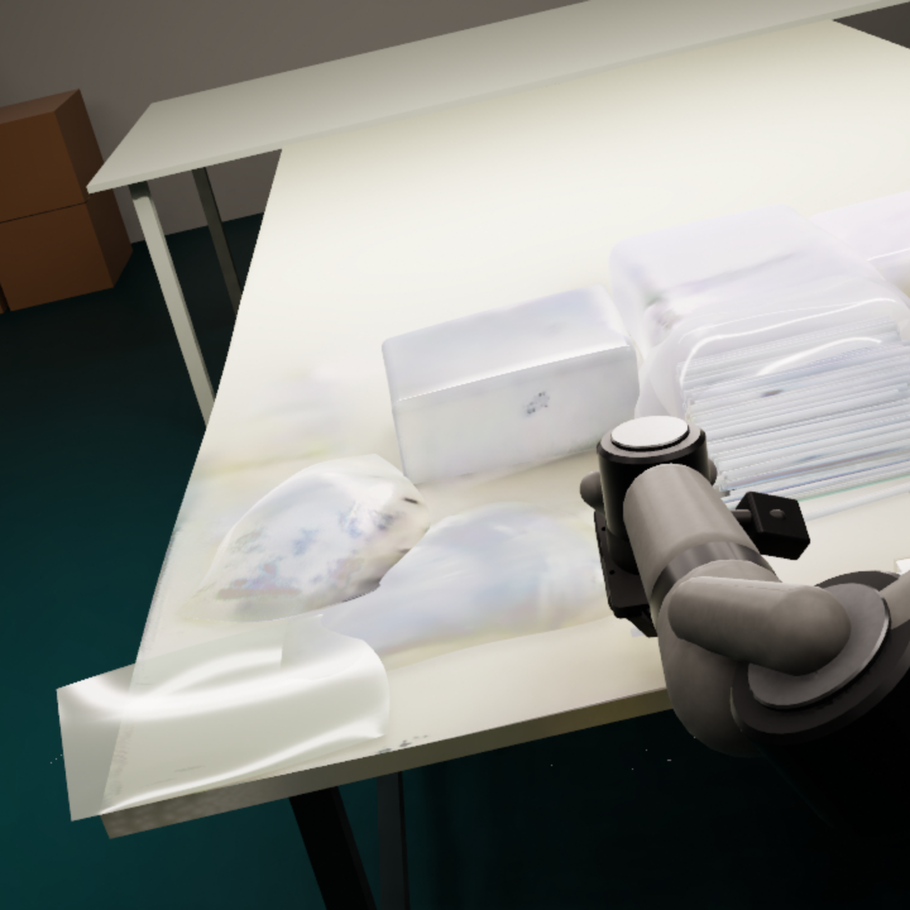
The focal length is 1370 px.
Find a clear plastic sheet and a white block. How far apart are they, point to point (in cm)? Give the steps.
Clear plastic sheet: at (320, 705), depth ≈ 104.7 cm
White block: at (523, 379), depth ≈ 134.1 cm
Gap across the image ≈ 31.2 cm
Depth gap = 134.1 − 104.7 = 29.4 cm
Straight-line distance = √(gap across the image² + depth gap²) = √(31.2² + 29.4²) = 42.9 cm
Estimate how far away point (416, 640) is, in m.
1.105
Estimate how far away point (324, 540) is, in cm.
123.1
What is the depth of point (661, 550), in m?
0.679
